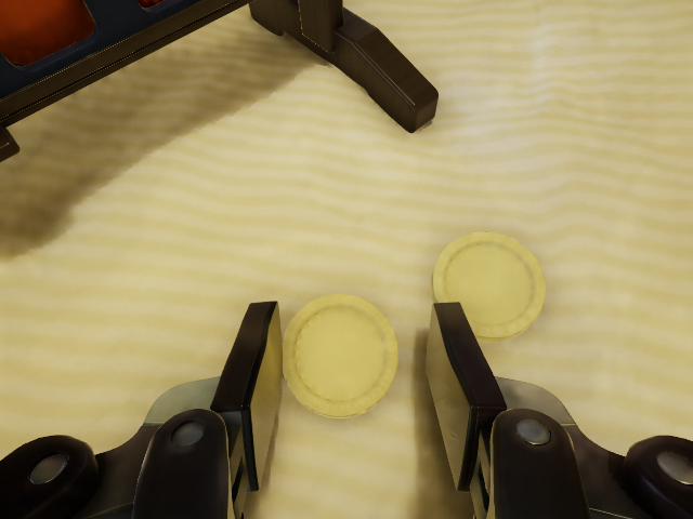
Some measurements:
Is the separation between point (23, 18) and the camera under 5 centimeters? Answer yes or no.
No
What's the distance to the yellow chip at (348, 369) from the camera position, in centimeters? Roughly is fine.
12 centimeters
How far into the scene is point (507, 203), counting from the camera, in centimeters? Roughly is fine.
14 centimeters
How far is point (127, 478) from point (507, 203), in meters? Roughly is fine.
0.13 meters
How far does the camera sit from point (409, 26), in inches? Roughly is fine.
8 inches
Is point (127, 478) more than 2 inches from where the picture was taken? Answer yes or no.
Yes
